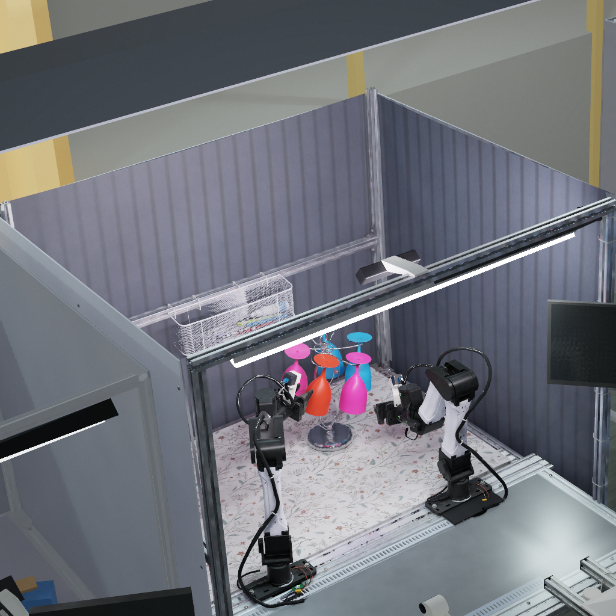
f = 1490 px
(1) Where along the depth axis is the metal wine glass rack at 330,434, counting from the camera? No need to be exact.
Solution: 4.6 metres
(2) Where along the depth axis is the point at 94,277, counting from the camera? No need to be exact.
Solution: 4.3 metres
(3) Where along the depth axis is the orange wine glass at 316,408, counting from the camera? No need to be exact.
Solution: 4.4 metres
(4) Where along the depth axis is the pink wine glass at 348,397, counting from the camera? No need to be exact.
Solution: 4.4 metres
